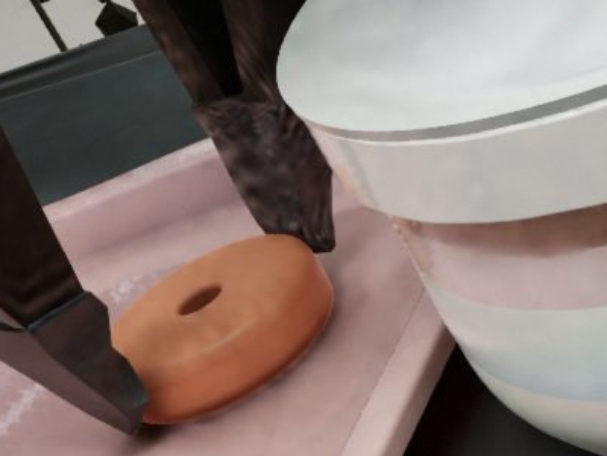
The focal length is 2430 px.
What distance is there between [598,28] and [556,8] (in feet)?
0.044

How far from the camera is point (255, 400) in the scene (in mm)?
353

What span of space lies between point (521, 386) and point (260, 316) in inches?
3.04

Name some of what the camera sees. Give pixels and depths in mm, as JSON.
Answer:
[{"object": "thick ring", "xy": [185, 348], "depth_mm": 353}]

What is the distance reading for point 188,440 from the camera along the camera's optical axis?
1.159 ft

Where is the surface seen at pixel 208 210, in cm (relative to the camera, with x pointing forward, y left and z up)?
(42.9, 1.7, 0.3)

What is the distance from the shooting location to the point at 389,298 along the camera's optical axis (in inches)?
14.18

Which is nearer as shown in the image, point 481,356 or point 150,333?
point 481,356

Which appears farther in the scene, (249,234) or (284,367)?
(249,234)

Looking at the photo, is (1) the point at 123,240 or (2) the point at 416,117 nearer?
(2) the point at 416,117

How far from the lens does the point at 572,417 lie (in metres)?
0.277

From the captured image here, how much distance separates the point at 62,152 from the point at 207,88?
149 millimetres

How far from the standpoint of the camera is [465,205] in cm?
26.0

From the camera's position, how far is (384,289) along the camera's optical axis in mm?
364

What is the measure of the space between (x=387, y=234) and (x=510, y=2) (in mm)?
92

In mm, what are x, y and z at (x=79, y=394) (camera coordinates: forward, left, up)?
(353, 33, -24)

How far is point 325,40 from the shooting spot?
0.987ft

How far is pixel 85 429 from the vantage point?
376 millimetres
